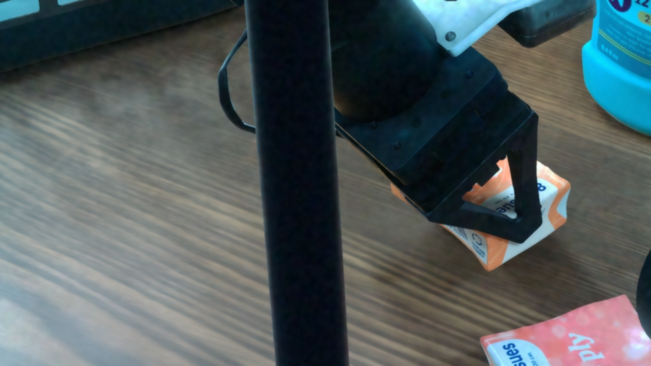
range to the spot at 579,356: 111.2 cm
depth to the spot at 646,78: 123.3 cm
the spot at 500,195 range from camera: 116.3 cm
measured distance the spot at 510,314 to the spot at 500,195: 5.7 cm
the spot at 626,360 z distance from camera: 110.6 cm
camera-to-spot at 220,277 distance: 119.9 cm
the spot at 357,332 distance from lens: 116.5 cm
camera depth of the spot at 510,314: 116.9 cm
